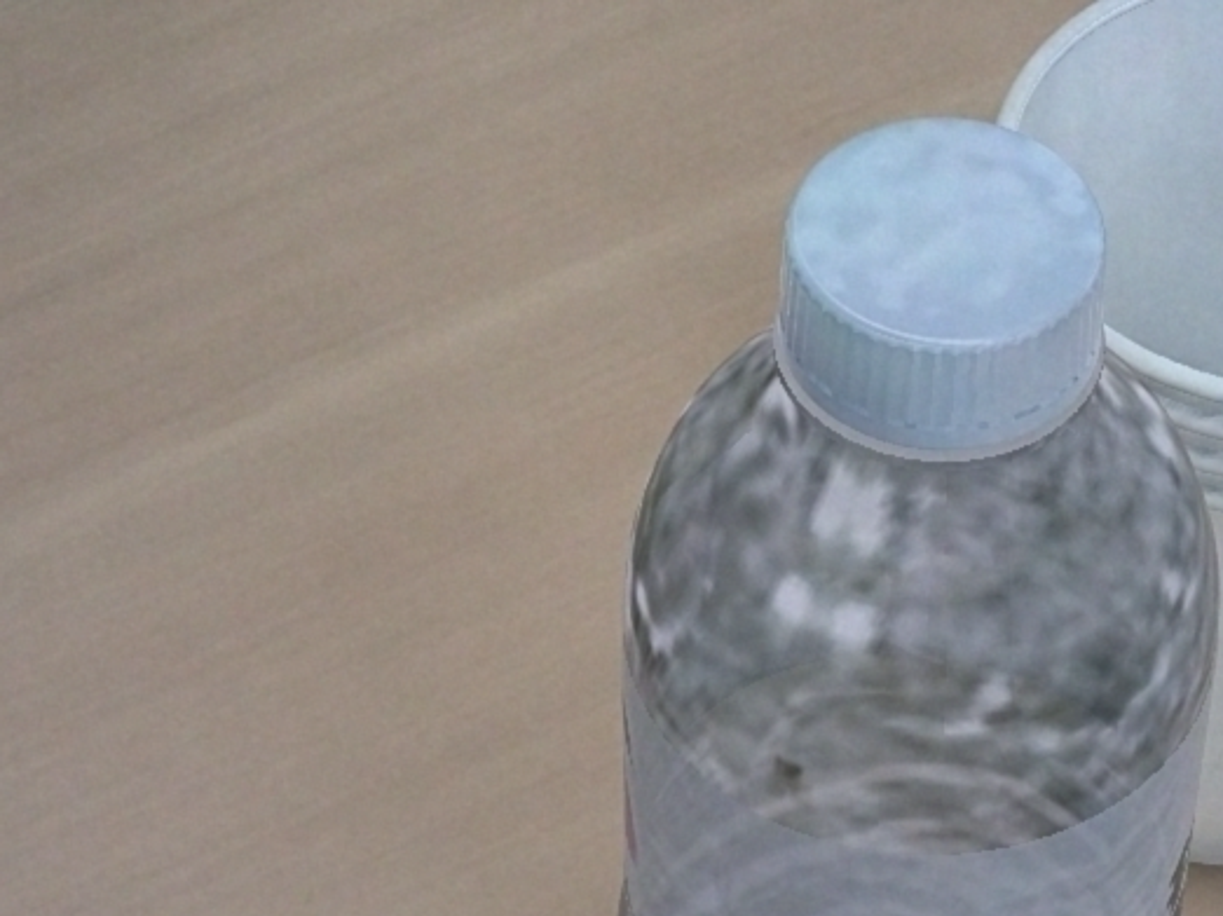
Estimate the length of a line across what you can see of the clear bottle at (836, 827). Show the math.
Real size: about 5.9 cm
Opposite edges: (623, 823), (1192, 835)
Apparent size = sqrt((1192 - 623)^2 + (835 - 823)^2) = 569 px
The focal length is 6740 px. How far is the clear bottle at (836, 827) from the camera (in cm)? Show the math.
Distance from the camera = focal length * real size / apparent size = 6740 * 5.9 / 569 = 69.9 cm
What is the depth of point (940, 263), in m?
0.64
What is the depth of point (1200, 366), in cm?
87.7
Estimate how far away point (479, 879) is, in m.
0.86
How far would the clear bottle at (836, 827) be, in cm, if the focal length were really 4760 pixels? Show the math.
Distance from the camera = focal length * real size / apparent size = 4760 * 5.9 / 569 = 49.4 cm
